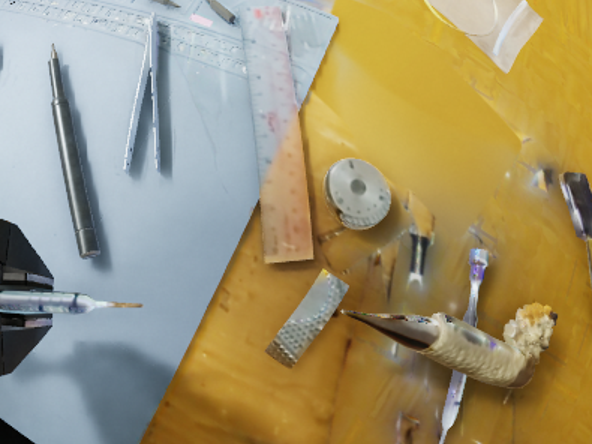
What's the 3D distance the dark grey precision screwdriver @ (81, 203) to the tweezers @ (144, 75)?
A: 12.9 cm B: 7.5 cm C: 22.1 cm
B
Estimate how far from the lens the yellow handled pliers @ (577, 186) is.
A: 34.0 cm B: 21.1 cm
B
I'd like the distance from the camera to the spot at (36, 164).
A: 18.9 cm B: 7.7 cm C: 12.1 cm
A
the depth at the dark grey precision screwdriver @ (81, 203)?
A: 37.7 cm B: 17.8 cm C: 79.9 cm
B
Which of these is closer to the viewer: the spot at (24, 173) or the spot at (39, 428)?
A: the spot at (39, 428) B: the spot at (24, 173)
A
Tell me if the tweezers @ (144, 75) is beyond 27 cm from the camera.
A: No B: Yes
A
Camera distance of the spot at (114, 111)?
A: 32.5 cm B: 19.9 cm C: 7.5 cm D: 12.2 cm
B
